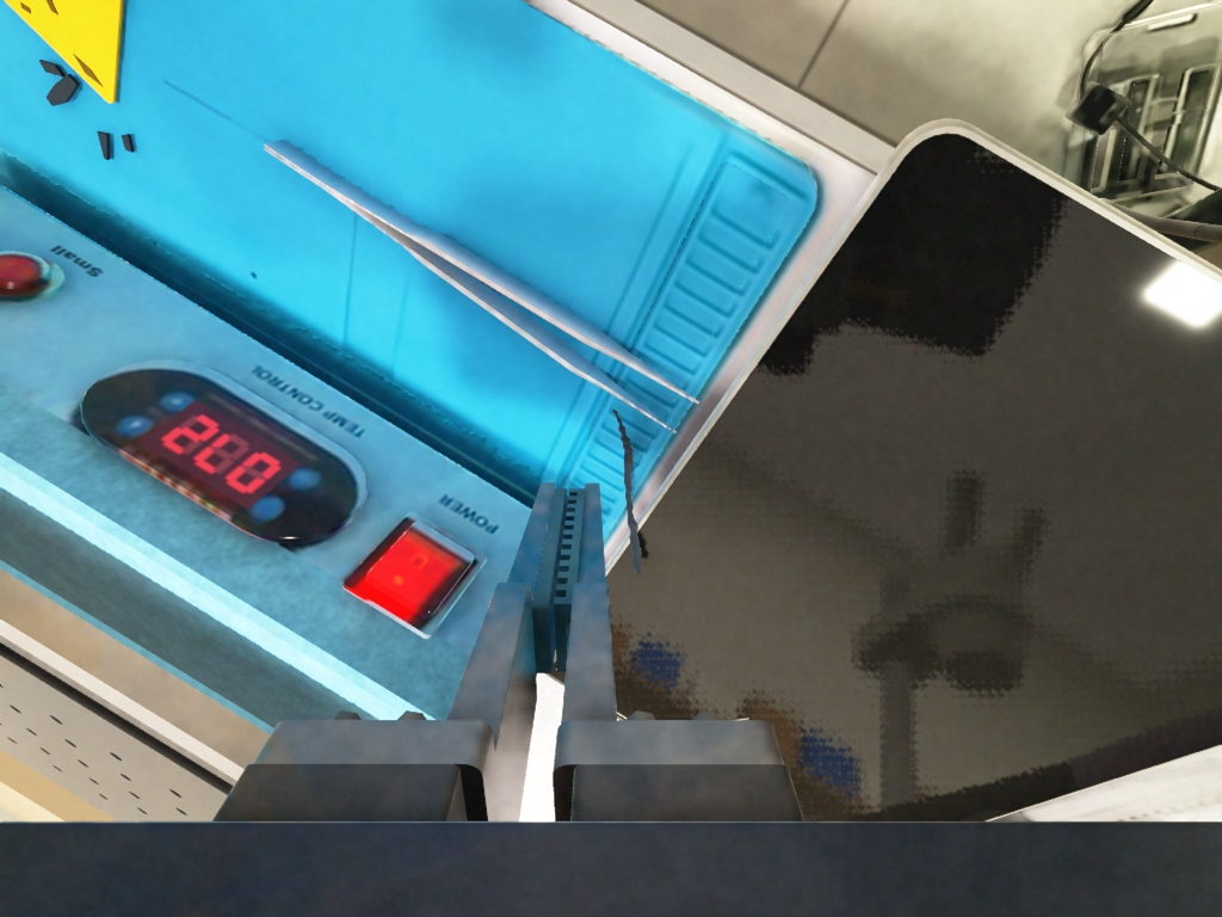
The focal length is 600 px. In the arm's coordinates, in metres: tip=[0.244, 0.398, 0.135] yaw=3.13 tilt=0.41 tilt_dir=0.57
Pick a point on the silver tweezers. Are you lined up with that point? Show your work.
Silver tweezers: pixel (397, 225)
Going straight down, the gripper lands at: (621, 433)
Error right in the image ~ -0.062 m
Error up in the image ~ 0.057 m
Image right, in the arm's axes = (cos(yaw), sin(yaw)) = (cos(3.13), sin(3.13)) = (-1.000, 0.012)
Image up, in the arm's axes = (-sin(yaw), cos(yaw)) = (-0.012, -1.000)
Move = error right * image right + error up * image up = -0.062 * (-1.000, 0.012) + 0.057 * (-0.012, -1.000) = (0.061, -0.058) m
Goal = tip + move = (0.244, 0.398) + (0.061, -0.058) = (0.305, 0.340) m
Distance to move = sqrt(0.061**2 + (-0.058)**2) = 0.084 m
Lined up (within 0.02 m)? 0.084 >= 0.02, so no
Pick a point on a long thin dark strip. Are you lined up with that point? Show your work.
Long thin dark strip: pixel (629, 487)
Going straight down, the gripper lands at: (621, 433)
Error right in the image ~ 0.005 m
Error up in the image ~ -0.017 m
Image right, in the arm's axes = (cos(yaw), sin(yaw)) = (cos(3.13), sin(3.13)) = (-1.000, 0.012)
Image up, in the arm's axes = (-sin(yaw), cos(yaw)) = (-0.012, -1.000)
Move = error right * image right + error up * image up = 0.005 * (-1.000, 0.012) + (-0.017) * (-0.012, -1.000) = (-0.005, 0.017) m
Goal = tip + move = (0.244, 0.398) + (-0.005, 0.017) = (0.239, 0.415) m
Distance to move = sqrt((-0.005)**2 + 0.017**2) = 0.018 m
Lined up (within 0.02 m)? 0.018 < 0.02, so yes
